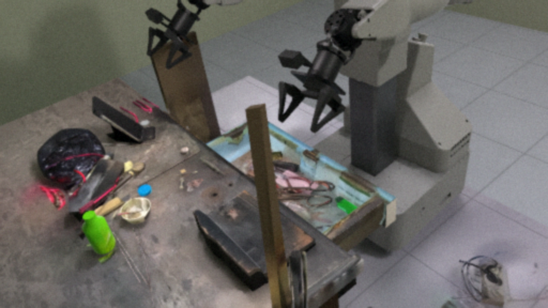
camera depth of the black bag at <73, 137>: 1.22m
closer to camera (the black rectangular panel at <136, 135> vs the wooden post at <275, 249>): the wooden post
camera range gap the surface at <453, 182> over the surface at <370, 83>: 0.28m
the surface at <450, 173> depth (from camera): 1.67m
